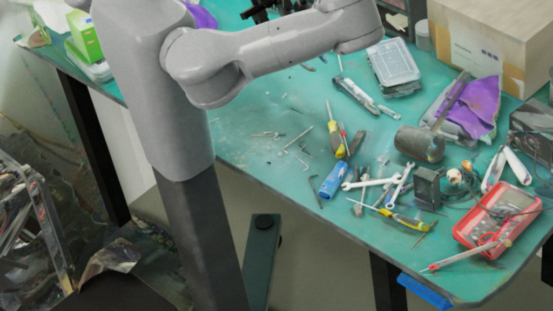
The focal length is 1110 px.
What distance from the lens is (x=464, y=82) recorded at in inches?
100.36

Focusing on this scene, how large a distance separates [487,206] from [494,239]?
0.302ft

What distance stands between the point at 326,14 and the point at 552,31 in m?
0.725

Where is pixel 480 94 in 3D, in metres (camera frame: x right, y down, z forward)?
(0.459, -0.137, 2.504)

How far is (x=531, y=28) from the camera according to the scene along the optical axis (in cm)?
243.5

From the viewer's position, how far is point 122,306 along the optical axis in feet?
8.767

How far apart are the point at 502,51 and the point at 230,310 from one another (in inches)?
35.22

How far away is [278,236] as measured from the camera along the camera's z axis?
3247 mm

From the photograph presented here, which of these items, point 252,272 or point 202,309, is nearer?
point 202,309

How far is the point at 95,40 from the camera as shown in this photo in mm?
2749

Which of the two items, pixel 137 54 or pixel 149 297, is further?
pixel 149 297

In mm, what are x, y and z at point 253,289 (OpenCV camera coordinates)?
(-65, 373, 3098)

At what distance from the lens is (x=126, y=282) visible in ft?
8.941

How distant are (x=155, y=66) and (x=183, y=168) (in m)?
0.307

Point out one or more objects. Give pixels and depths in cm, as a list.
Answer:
- clear lidded parts box (388, 67): 259.6 cm
- purple cloth (474, 108): 248.5 cm
- dark grey rectangular block (427, 195): 229.4 cm
- dark grey mallet (416, 138): 239.6 cm

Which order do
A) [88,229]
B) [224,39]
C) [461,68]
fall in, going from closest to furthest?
[224,39], [461,68], [88,229]

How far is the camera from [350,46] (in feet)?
6.474

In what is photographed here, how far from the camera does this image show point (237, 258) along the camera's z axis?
2.625 m
